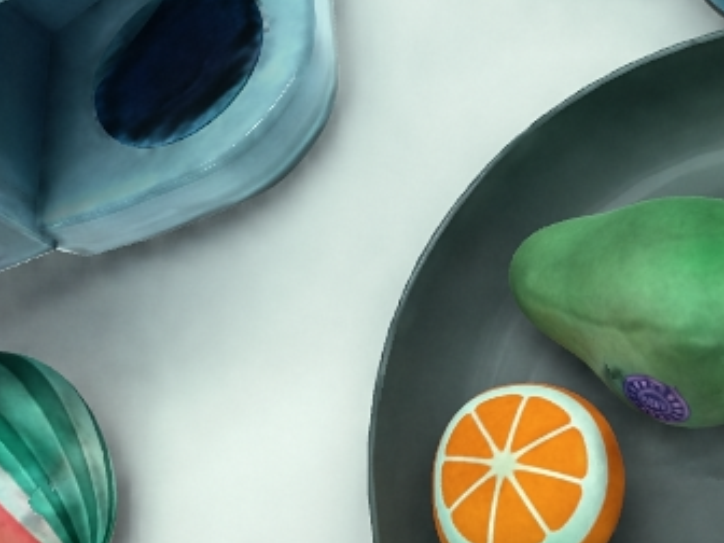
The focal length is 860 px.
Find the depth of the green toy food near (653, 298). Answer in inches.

8.5 inches

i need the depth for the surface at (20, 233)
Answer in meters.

0.347 meters

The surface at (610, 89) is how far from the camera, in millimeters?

276 millimeters

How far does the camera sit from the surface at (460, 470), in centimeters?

23.8 centimeters

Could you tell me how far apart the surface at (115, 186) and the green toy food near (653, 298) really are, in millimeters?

217 millimeters

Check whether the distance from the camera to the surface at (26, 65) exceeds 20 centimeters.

yes

